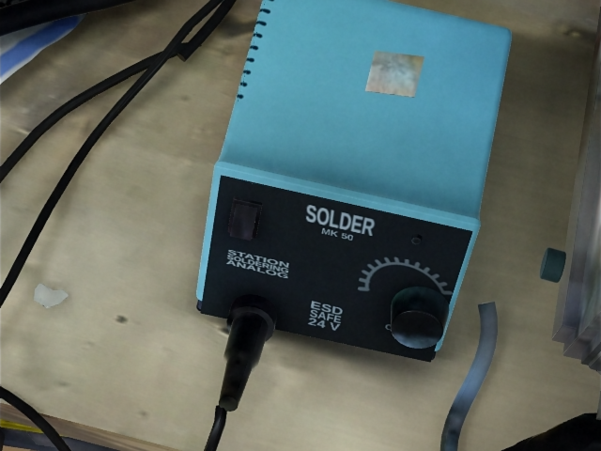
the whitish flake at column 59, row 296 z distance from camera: 0.61 metres
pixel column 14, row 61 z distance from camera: 0.64 metres
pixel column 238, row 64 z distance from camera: 0.65 metres
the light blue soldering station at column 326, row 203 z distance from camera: 0.53 metres
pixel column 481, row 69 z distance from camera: 0.57 metres
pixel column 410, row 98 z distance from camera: 0.56 metres
